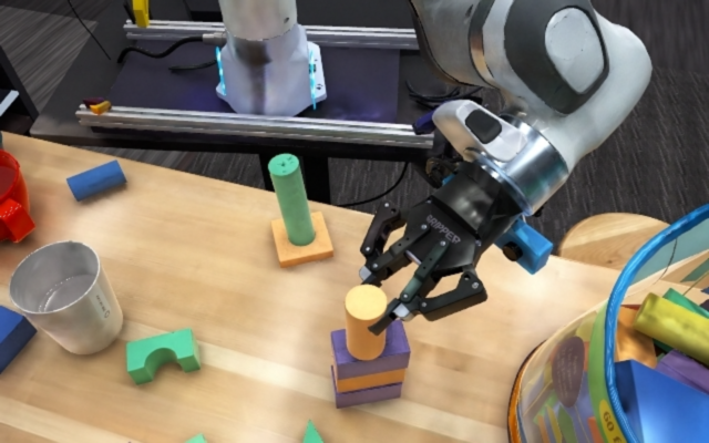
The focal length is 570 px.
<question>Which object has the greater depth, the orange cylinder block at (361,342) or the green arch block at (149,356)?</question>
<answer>The green arch block</answer>
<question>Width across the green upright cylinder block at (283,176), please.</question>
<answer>Approximately 37 mm</answer>
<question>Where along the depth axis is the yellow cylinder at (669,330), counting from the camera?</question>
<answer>Approximately 505 mm</answer>
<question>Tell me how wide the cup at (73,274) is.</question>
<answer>Approximately 97 mm</answer>
